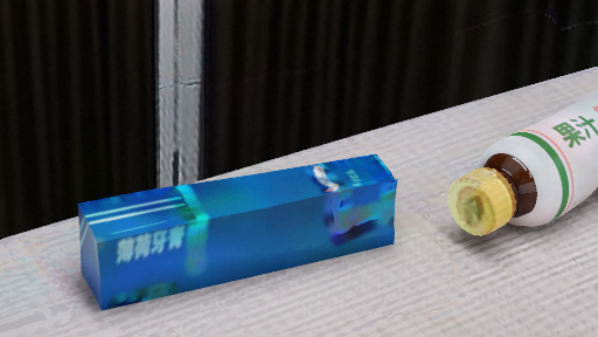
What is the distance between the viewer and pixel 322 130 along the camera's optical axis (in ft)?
4.651

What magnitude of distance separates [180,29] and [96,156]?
0.477ft

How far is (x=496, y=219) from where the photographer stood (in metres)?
0.879

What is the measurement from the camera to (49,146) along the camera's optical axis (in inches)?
49.62

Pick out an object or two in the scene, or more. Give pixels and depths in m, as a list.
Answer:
- blue box [264, 207]: 0.840 m

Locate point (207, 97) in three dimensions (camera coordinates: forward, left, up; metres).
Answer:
(1.378, 0.092, 0.071)

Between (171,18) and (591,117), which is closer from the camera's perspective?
(591,117)

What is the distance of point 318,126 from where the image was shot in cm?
141.1

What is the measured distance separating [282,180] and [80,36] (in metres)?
0.430

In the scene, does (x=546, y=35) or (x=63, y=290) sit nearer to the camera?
(x=63, y=290)

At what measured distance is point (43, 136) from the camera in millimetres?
1247

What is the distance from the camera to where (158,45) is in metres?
1.313

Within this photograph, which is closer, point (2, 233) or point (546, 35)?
point (2, 233)

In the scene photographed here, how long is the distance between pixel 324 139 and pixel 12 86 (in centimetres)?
36.1

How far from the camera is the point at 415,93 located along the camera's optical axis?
1409 millimetres

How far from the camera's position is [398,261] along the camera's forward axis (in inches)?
34.92

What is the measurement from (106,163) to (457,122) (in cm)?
41.4

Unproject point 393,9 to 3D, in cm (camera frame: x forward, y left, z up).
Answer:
(135.6, -9.2, 15.6)
